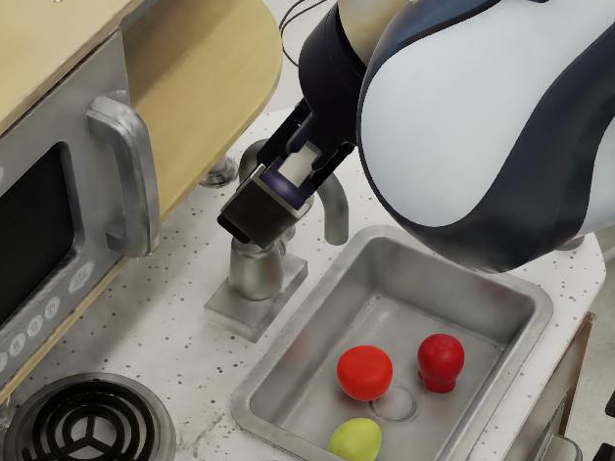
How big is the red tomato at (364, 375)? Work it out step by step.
Actual span ≈ 4.8 cm
Endpoints: (364, 345), (364, 401)
Apparent span = 401 − 345 = 56 px
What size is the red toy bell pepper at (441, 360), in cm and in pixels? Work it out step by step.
Actual span ≈ 5.3 cm
Endpoints: (441, 333), (441, 393)
Apparent span = 393 − 333 = 60 px
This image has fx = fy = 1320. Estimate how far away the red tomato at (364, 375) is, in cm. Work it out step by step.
Distance from the camera = focal length × actual span / apparent span = 1320 × 4.8 / 56 = 113.1 cm
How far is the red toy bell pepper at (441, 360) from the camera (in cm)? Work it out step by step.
Distance from the camera = focal length × actual span / apparent span = 1320 × 5.3 / 60 = 116.6 cm
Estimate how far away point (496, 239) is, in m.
0.44
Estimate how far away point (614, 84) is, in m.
0.40
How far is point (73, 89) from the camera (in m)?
0.73
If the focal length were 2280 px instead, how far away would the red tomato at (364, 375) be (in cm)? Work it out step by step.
Distance from the camera = focal length × actual span / apparent span = 2280 × 4.8 / 56 = 195.4 cm
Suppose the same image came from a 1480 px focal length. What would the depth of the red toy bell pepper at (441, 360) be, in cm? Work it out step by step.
Distance from the camera = focal length × actual span / apparent span = 1480 × 5.3 / 60 = 130.7 cm
